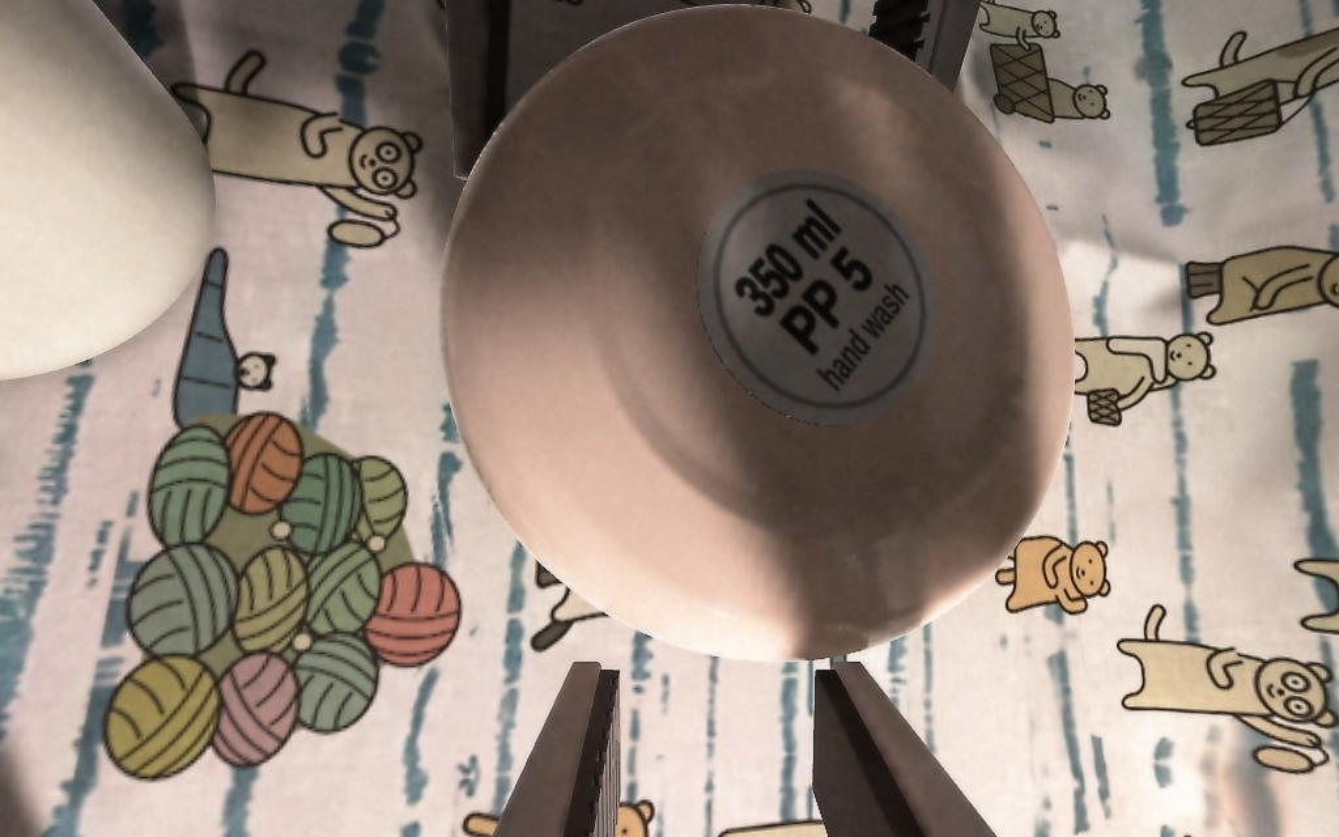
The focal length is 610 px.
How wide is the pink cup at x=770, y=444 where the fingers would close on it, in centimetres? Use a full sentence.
The pink cup at x=770, y=444 is approximately 7.6 centimetres in width.
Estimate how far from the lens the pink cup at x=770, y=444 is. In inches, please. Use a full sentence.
Seen from the camera, the pink cup at x=770, y=444 lies at a depth of 2.5 inches.
